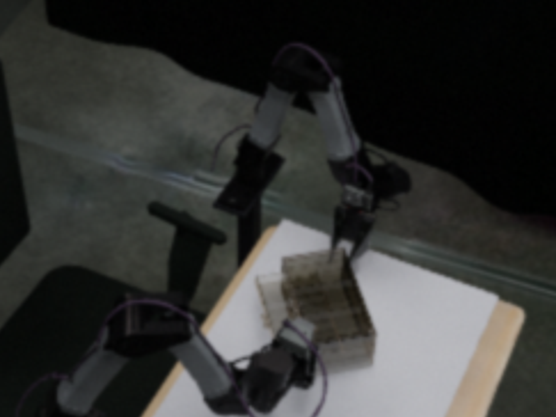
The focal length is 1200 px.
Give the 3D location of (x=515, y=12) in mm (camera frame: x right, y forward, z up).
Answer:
(651, 3267, 535)

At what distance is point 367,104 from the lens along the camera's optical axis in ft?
12.51

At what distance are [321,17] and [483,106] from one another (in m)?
0.58

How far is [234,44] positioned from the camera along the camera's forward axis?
3.96m

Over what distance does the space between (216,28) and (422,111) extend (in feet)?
2.44

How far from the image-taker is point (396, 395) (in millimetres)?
2362

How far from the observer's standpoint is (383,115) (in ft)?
12.48

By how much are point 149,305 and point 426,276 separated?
2.573ft

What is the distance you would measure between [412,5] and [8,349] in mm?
1538

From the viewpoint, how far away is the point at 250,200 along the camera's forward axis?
2.71 m

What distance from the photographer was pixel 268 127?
2.59 m

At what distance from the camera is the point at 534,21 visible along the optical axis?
127.18 inches

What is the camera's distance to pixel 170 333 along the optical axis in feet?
6.47

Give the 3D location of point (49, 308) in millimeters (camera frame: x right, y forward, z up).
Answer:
(-523, 2799, -229)

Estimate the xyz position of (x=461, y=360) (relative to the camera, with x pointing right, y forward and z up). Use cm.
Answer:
(37.2, 242.6, -31.0)

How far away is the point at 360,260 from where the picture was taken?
2.62 meters
